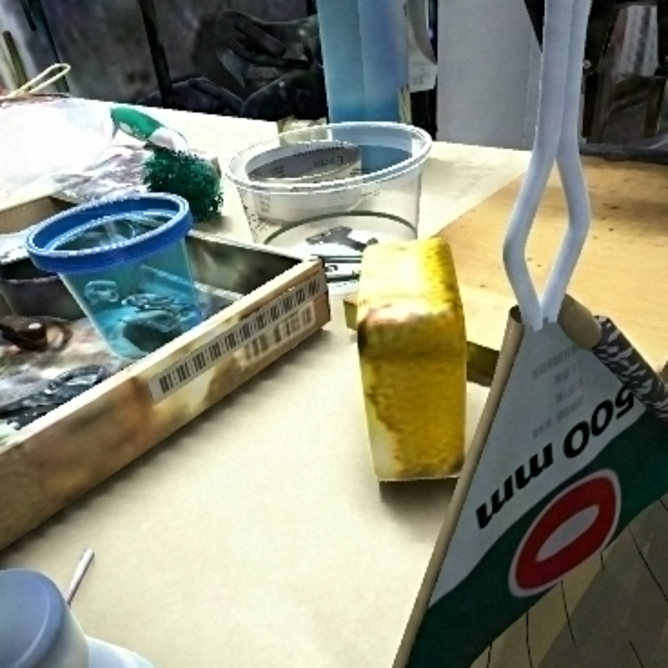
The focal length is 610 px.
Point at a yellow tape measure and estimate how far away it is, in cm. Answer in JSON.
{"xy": [418, 333], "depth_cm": 17.8}
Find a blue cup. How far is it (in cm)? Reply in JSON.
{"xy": [135, 265], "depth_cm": 26.1}
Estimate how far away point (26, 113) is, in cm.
60.1
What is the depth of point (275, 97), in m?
1.36
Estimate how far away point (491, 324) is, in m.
0.26
